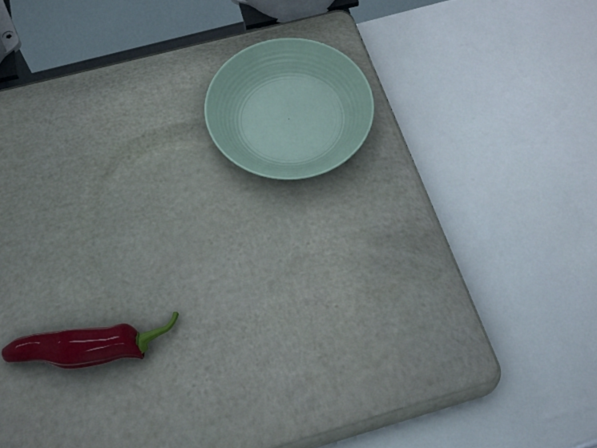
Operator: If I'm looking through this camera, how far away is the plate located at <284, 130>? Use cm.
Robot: 91.5
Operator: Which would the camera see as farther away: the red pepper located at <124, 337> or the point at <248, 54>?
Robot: point at <248, 54>
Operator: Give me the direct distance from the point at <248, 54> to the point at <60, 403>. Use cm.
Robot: 44.8
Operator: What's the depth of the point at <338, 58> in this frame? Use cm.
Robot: 93.1
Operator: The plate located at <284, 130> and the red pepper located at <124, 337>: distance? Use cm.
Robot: 30.4
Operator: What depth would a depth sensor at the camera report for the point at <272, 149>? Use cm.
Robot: 90.4
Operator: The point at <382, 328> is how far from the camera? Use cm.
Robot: 81.2
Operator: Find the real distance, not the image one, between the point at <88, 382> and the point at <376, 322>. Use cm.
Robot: 29.9
